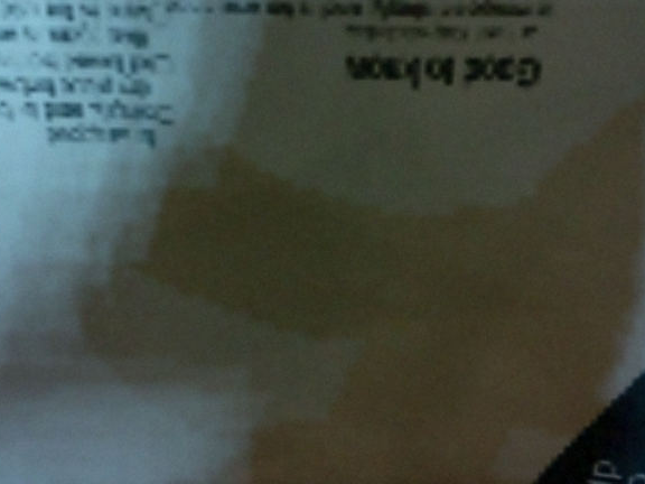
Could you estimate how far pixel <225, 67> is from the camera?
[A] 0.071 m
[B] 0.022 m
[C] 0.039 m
[A] 0.071 m
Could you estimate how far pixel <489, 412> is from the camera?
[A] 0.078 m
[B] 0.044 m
[A] 0.078 m
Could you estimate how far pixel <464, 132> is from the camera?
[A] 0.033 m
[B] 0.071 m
[B] 0.071 m
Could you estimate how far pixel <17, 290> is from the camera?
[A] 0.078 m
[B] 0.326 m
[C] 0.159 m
[A] 0.078 m
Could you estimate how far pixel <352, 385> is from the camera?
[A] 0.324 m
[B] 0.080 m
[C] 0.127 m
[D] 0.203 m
[B] 0.080 m
